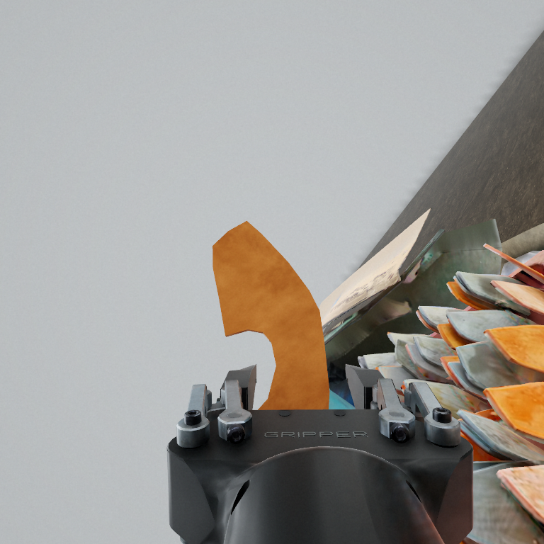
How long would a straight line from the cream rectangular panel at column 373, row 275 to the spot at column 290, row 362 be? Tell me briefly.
The distance is about 58.3 cm.
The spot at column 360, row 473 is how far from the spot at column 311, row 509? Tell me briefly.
It's about 1.6 cm.
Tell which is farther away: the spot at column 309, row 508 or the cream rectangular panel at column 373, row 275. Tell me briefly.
Farther: the cream rectangular panel at column 373, row 275
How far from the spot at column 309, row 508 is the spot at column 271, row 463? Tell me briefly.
roughly 2.1 cm
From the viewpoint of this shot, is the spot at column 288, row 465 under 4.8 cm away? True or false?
False.
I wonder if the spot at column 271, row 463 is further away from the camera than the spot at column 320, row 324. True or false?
False.
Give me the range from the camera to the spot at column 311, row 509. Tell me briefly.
6.4 cm from the camera.
